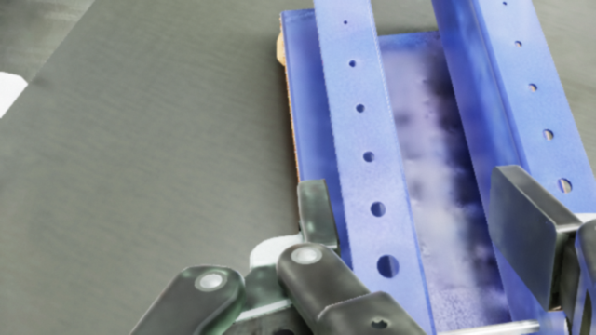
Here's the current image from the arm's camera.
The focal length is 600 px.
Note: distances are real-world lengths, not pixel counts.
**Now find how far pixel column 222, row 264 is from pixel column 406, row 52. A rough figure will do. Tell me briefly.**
Pixel column 406, row 52 and pixel column 222, row 264 are 16cm apart.

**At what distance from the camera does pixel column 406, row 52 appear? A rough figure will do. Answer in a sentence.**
The camera sees pixel column 406, row 52 at a depth of 34cm.

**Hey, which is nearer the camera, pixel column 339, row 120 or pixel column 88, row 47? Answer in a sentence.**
Measured from the camera, the closer of pixel column 339, row 120 and pixel column 88, row 47 is pixel column 339, row 120.

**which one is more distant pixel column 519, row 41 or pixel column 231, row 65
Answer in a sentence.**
As for pixel column 519, row 41 and pixel column 231, row 65, the farther away is pixel column 231, row 65.

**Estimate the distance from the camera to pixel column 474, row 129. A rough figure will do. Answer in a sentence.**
Seen from the camera, pixel column 474, row 129 lies at a depth of 27cm.

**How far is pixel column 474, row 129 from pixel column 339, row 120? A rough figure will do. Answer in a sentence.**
The distance of pixel column 474, row 129 from pixel column 339, row 120 is about 7cm.

